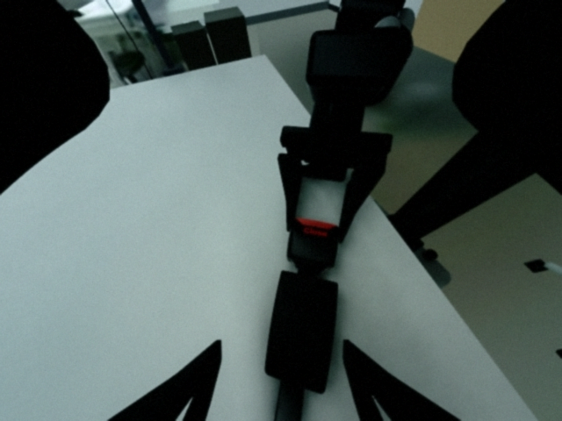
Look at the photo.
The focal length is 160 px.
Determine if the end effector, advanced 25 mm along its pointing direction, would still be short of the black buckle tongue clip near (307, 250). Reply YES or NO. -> YES
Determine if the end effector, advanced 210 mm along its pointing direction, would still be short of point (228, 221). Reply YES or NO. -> NO
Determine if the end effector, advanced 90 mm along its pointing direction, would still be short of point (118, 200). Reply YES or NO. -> YES
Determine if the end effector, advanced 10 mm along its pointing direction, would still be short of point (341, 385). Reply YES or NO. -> YES
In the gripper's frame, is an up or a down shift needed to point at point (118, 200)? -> up
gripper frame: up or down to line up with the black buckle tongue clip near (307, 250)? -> up
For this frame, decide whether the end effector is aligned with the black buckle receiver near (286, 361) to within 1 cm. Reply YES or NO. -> NO
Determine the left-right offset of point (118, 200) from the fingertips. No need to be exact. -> left by 24 cm
